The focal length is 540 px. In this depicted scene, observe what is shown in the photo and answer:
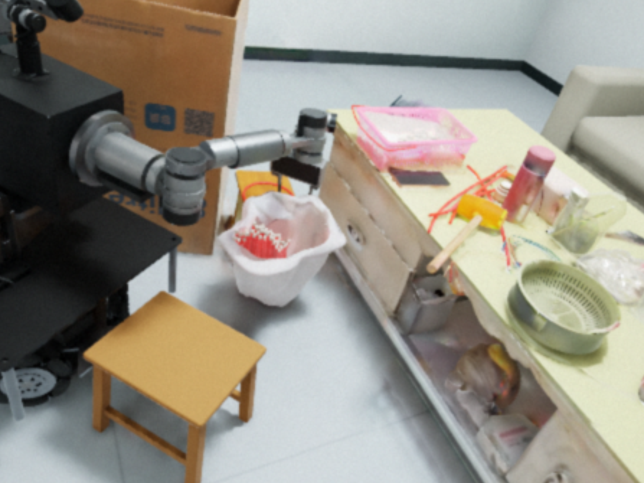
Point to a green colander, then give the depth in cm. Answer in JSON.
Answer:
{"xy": [572, 320], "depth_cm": 115.8}

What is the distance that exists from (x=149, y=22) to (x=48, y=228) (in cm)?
55.5

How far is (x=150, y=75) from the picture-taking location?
142.7 cm

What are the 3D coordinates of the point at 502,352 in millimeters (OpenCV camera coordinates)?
(465, 286, 1366)

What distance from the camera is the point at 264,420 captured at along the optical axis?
55.09 inches

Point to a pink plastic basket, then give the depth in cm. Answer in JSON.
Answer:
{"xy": [395, 154], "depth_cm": 147.4}

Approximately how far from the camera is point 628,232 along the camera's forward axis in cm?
152.3

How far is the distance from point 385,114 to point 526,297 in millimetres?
755

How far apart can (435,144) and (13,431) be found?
4.116 ft

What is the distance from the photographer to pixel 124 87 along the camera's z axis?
1.45m

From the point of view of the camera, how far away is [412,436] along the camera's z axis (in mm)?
1439

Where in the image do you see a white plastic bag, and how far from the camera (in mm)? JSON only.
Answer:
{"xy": [319, 234], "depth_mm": 1605}

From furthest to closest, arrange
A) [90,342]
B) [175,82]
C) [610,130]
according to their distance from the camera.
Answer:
[610,130] > [175,82] > [90,342]

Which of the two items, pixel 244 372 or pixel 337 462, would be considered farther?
pixel 337 462

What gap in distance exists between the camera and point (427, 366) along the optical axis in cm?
145.9

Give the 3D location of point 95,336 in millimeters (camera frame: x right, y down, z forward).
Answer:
(-542, 228, 1333)

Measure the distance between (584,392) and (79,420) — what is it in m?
1.12

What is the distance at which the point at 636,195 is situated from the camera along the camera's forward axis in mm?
2227

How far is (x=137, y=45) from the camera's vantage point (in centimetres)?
137.6

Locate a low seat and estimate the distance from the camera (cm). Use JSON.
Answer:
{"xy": [172, 335], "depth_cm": 121.7}

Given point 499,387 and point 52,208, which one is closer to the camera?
point 52,208
